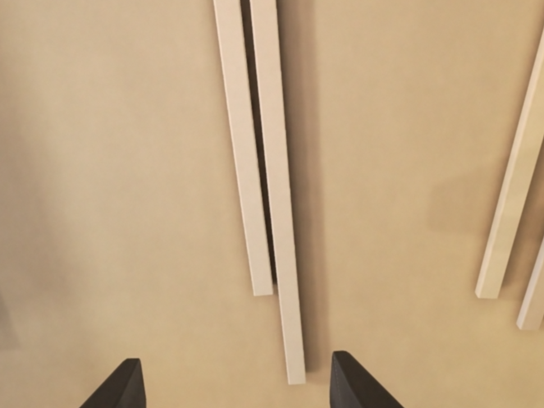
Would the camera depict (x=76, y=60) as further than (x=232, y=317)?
No

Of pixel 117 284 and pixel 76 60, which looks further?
pixel 117 284

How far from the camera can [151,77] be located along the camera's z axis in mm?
133

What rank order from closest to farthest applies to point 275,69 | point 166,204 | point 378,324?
1. point 275,69
2. point 166,204
3. point 378,324

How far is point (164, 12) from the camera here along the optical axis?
12.5 centimetres

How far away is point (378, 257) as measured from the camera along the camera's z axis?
6.28 inches

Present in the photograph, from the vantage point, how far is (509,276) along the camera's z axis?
0.163 metres

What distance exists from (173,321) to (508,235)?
0.341ft

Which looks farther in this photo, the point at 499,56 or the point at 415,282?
the point at 415,282

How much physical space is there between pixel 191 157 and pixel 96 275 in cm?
5.1

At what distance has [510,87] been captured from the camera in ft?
0.445

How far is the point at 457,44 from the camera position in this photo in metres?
0.130

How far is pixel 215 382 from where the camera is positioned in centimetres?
18.3

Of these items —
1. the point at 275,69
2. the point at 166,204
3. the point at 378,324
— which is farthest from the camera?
the point at 378,324

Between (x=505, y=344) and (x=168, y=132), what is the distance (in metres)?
0.127

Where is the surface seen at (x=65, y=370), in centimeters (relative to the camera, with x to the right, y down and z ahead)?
(-7.2, 5.8, 18.0)

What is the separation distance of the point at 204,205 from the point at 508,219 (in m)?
0.084

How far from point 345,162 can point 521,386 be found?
106 mm

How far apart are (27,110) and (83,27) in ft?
0.091

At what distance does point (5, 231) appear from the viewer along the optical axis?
15.4cm

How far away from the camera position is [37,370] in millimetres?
180

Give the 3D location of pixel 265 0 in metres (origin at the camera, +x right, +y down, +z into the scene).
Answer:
(-0.001, -0.047, 0.121)

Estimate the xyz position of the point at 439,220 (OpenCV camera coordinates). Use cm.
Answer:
(4.8, 0.5, 15.4)
